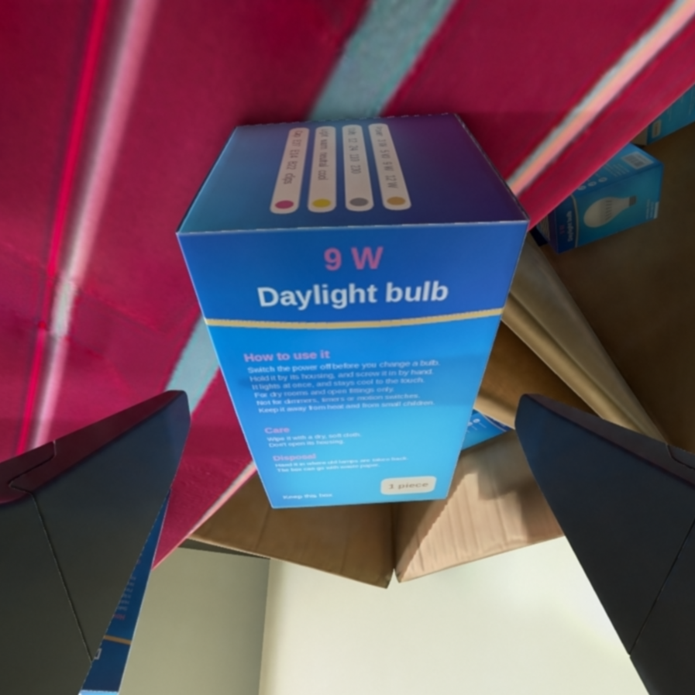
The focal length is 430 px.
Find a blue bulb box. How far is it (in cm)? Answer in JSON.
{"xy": [381, 279], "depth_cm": 8.9}
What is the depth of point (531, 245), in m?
0.59
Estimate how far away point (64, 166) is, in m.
0.14
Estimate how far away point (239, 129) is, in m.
0.13
